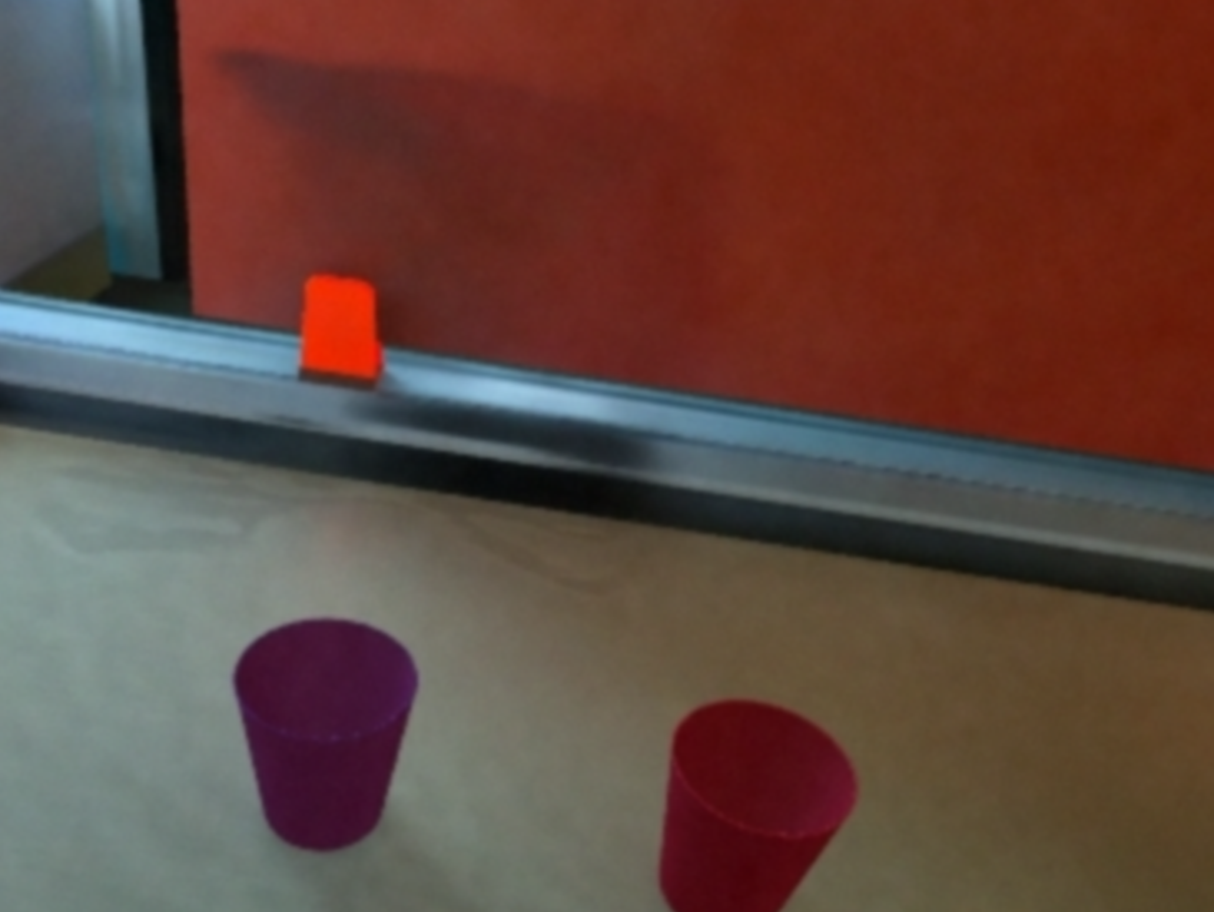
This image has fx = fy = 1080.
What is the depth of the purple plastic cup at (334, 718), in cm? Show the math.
Physical size ≈ 10.3 cm
Edge pixels: (311, 620), (362, 838)
Size in pixels = √((362 − 311)² + (838 − 620)²) = 224 px
Distance from the camera = focal length × physical size / size in pixels = 1080 × 10.3 / 224 = 49.7 cm
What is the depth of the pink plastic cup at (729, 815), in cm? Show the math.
Physical size ≈ 10.5 cm
Edge pixels: (666, 905), (801, 716)
Size in pixels = √((801 − 666)² + (905 − 716)²) = 232 px
Distance from the camera = focal length × physical size / size in pixels = 1080 × 10.5 / 232 = 48.9 cm
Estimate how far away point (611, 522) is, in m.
0.756
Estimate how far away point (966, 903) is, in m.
0.521
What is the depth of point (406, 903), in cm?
48.4
